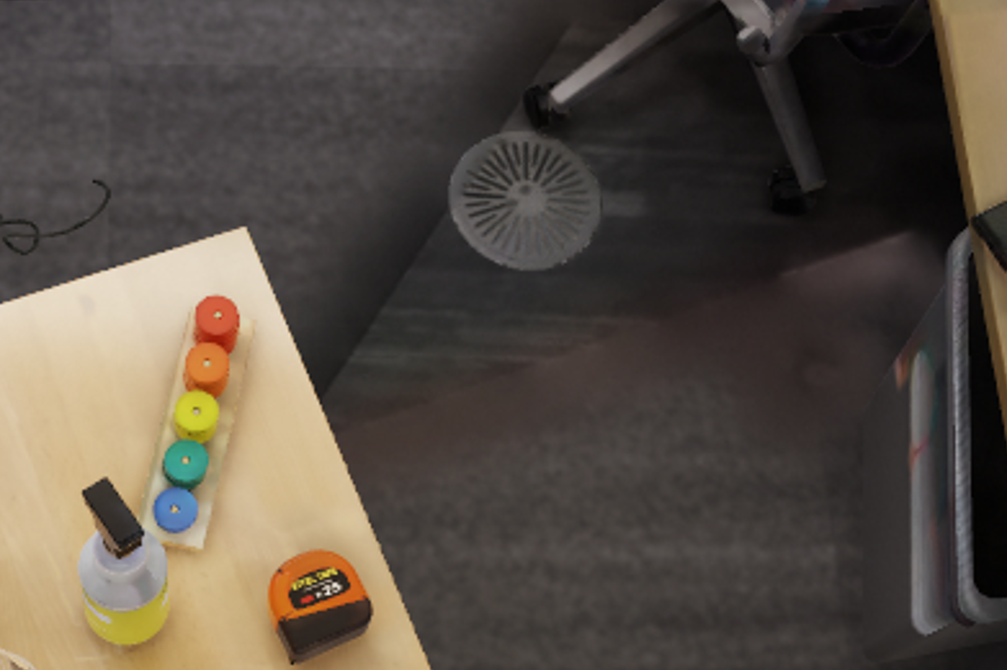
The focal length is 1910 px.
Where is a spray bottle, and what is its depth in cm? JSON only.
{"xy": [135, 612], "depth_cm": 147.7}
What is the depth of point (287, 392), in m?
1.667
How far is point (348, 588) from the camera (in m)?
1.559
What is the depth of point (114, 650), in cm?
157.1
